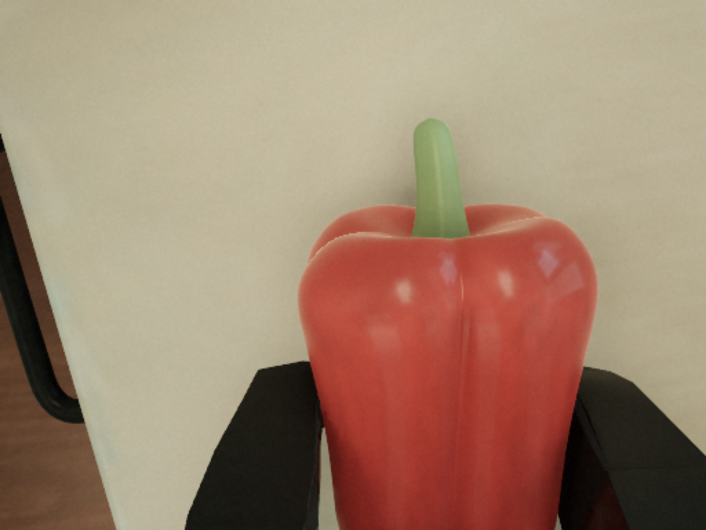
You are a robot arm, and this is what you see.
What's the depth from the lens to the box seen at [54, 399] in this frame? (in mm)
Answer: 208 millimeters.
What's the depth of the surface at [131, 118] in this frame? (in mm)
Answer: 131 millimeters.
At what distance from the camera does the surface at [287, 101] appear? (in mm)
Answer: 128 millimeters.
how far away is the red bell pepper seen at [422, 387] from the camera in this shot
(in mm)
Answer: 83 millimeters.
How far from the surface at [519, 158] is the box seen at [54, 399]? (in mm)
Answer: 170 millimeters.
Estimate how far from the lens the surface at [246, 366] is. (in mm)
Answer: 138 millimeters.
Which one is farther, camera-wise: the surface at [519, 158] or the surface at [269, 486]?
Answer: The surface at [519, 158].
